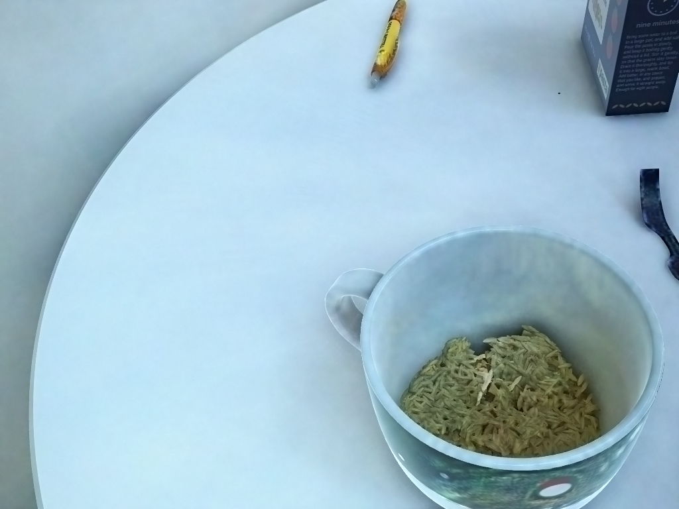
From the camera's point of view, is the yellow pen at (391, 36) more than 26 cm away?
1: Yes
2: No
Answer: 1
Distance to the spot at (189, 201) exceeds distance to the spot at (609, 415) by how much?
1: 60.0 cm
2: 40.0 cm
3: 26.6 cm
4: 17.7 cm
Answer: 4
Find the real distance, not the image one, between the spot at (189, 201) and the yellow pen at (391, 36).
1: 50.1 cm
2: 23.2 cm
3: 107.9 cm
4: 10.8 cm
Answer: 2
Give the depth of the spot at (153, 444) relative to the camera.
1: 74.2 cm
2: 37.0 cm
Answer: 2
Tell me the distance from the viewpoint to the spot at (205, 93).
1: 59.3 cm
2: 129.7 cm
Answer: 1
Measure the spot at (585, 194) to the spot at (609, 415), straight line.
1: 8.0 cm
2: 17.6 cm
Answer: 2
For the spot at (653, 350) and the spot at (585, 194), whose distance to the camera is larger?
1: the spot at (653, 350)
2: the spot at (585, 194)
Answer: 2
